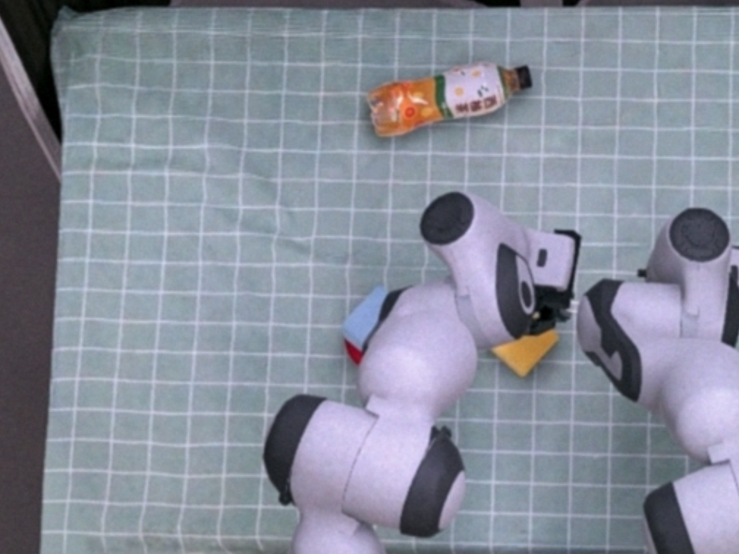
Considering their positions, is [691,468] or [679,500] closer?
[679,500]

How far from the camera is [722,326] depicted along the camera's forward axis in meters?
3.977

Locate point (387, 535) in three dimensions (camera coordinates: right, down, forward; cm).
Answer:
(2.3, 31.9, 434.5)

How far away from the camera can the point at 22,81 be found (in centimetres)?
449.9

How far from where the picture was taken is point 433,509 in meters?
3.662

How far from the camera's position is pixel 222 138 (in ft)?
14.736

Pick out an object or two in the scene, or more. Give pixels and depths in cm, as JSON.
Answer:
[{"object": "orange drink bottle", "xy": [486, 87], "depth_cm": 442.3}]

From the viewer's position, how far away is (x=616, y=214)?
4.433m

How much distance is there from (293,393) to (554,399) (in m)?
0.326

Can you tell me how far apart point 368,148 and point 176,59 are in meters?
0.278

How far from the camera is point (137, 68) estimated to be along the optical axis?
4528 mm

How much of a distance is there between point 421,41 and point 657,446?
23.97 inches

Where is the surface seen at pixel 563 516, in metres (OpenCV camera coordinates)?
(0.239, 0.295, 4.336)

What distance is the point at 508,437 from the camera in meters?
4.367

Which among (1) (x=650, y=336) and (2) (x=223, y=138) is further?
(2) (x=223, y=138)

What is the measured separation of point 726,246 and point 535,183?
52.4cm

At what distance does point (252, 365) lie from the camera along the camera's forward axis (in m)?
4.413
